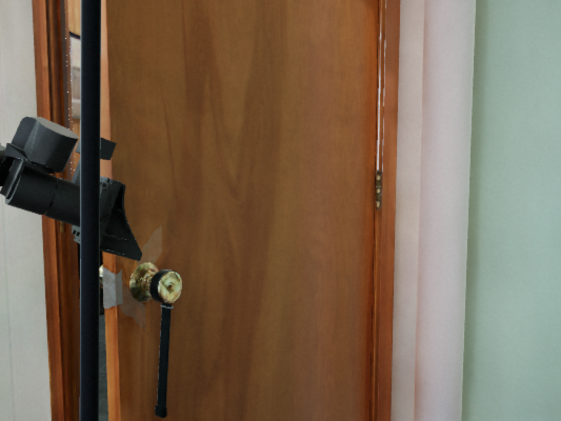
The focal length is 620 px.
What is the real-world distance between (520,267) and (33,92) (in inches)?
55.05

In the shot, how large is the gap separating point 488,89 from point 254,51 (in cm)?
68.1

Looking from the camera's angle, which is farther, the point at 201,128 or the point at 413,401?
the point at 413,401

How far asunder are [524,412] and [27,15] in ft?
5.588

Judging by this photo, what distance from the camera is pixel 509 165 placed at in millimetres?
1561

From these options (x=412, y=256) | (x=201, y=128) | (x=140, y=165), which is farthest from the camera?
(x=412, y=256)

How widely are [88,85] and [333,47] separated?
1068 millimetres

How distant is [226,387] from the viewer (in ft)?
4.114

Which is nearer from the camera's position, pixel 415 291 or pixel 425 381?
pixel 425 381

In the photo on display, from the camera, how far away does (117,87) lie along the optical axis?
0.981 metres

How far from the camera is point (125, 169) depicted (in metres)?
1.005

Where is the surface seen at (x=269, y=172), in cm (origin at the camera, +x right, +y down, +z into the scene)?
(-2.3, -8.2, 132.0)

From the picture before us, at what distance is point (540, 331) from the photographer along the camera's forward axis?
1538mm

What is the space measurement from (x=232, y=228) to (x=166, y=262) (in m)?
0.182

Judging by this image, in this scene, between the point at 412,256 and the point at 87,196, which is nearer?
the point at 87,196

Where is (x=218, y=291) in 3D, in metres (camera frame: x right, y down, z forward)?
(-0.122, 0.158, 1.211)

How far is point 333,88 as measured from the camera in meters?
1.503

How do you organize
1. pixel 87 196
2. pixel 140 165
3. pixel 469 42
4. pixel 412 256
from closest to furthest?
pixel 87 196
pixel 140 165
pixel 469 42
pixel 412 256

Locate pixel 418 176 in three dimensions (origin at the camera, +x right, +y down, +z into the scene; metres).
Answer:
(0.385, -0.095, 1.713)

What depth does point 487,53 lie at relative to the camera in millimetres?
1580

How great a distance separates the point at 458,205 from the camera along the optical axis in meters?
1.560

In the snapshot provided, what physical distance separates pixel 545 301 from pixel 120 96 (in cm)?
113.6

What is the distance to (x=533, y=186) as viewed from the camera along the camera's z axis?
4.993ft
